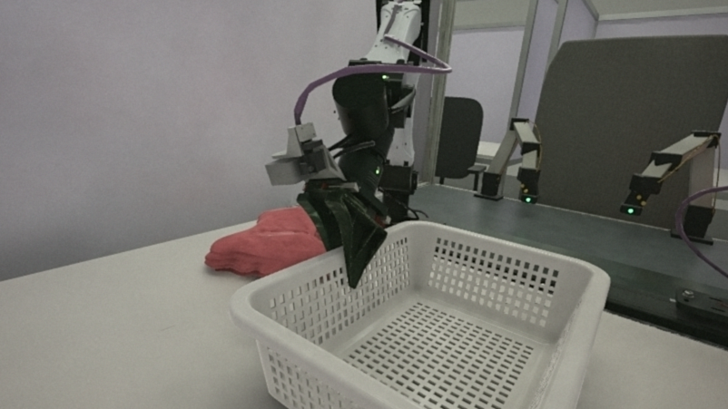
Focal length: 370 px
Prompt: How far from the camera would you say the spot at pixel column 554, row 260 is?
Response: Roughly 46.5 cm.

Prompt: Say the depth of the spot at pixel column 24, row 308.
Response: Roughly 46.2 cm.

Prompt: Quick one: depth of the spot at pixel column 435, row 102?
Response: Roughly 156.9 cm.

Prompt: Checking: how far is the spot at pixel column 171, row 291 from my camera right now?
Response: Roughly 52.9 cm.

